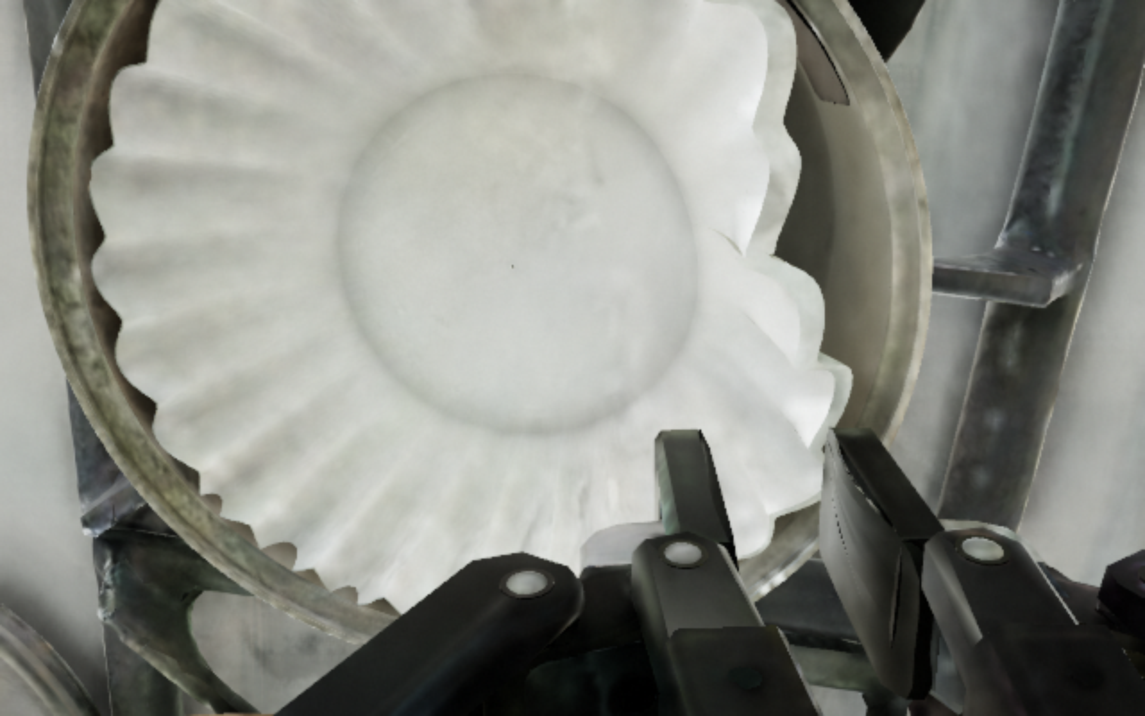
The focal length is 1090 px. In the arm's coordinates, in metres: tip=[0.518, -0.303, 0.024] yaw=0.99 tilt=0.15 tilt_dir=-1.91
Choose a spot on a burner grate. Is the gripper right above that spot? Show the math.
Burner grate: at (1076, 119)
Spot straight below the gripper: (758, 376)
Offset right in the picture ≈ 0.069 m
Offset up in the picture ≈ 0.045 m
Picture right, in the arm's axes = (cos(yaw), sin(yaw)) = (cos(0.99), sin(0.99)) = (0.549, 0.836)
Picture up, in the arm's axes = (-sin(yaw), cos(yaw)) = (-0.836, 0.549)
Move = offset right × picture right + offset up × picture up = 0.069 × (0.549, 0.836) + 0.045 × (-0.836, 0.549) = (0.000, 0.082) m
New position = tip + move = (0.518, -0.303) + (0.000, 0.082) = (0.518, -0.221) m
Length of the move = √(0.000² + 0.082²) = 0.082 m
Lined up (within 0.02 m)? 0.082 ≥ 0.02, so no
